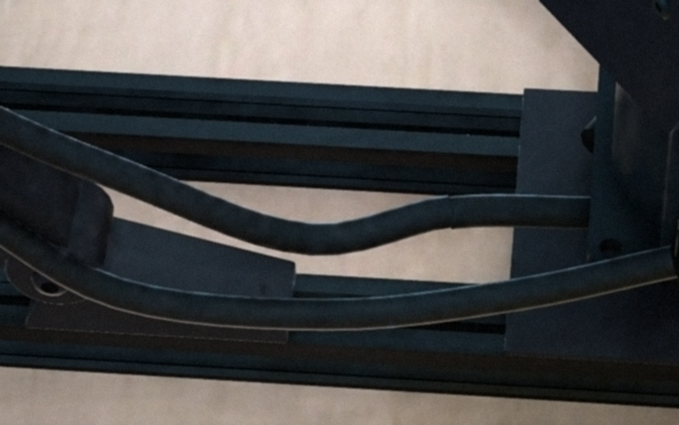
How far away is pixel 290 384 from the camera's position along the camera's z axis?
1.978 ft

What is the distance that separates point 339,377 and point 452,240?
48mm

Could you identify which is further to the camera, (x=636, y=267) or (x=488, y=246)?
(x=488, y=246)

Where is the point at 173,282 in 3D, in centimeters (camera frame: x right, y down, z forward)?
(-3.6, 1.5, 58.7)

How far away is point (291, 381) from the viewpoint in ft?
1.974

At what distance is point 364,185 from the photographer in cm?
63.6

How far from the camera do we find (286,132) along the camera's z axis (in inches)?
24.74

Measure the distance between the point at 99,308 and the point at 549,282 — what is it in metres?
0.100

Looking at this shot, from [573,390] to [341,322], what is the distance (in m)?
0.058

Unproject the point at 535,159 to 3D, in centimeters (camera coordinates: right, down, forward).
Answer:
(4.5, -1.2, 61.8)

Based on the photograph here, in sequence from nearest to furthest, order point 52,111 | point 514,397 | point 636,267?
1. point 636,267
2. point 514,397
3. point 52,111

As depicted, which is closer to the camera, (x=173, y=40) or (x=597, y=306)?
(x=597, y=306)

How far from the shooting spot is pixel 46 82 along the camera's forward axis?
2.102 ft

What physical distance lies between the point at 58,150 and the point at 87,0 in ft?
0.429

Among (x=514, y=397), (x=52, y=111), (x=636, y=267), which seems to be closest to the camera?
(x=636, y=267)

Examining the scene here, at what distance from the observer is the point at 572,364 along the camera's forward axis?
1.922ft

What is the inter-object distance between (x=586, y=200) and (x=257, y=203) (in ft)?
0.289

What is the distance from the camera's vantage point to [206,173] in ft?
2.097

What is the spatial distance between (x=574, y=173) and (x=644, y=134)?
0.193 feet

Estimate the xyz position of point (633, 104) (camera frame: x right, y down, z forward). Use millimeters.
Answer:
(61, -22, 557)

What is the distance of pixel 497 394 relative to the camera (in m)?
0.598

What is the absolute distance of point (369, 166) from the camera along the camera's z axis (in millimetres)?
638
